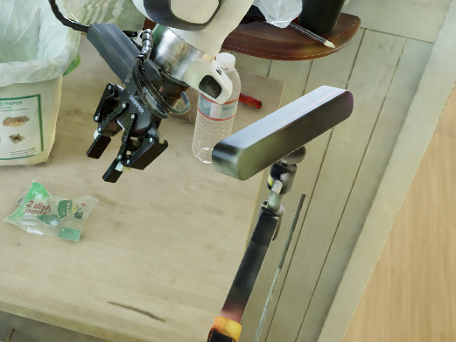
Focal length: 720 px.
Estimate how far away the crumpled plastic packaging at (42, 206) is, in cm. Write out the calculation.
Real size ≈ 11.0 cm
Opposite edges: (19, 195), (83, 226)
Size in pixels = sqrt((83 - 19)^2 + (226 - 195)^2) = 71 px
Depth = focal length * real size / size in pixels = 720 * 11.0 / 71 = 111.5 cm
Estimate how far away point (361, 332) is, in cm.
206.7
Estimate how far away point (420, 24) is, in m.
1.28
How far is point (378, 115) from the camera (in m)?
1.41
